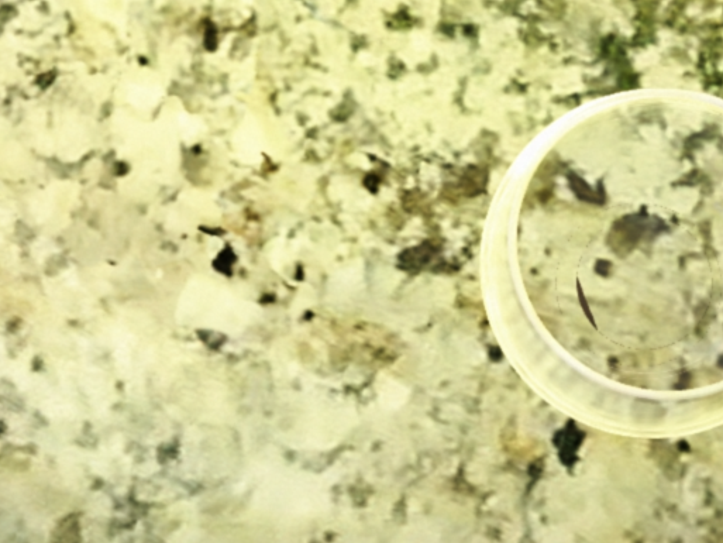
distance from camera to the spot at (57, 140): 51.3 cm
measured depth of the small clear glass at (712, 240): 49.3 cm
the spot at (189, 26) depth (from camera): 51.4 cm
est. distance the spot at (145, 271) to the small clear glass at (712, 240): 15.1 cm
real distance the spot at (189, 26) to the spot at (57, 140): 4.8 cm
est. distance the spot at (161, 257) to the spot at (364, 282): 5.5 cm
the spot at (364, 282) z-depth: 50.2 cm
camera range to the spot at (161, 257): 50.7 cm
